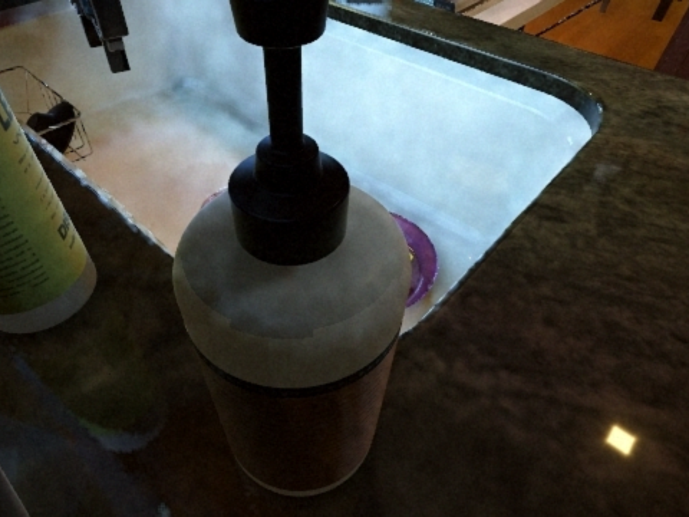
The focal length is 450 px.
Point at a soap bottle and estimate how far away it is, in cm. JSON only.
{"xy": [303, 352], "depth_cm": 10.3}
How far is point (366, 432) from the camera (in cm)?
16.2
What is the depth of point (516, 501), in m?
0.189
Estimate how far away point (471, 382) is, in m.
0.226
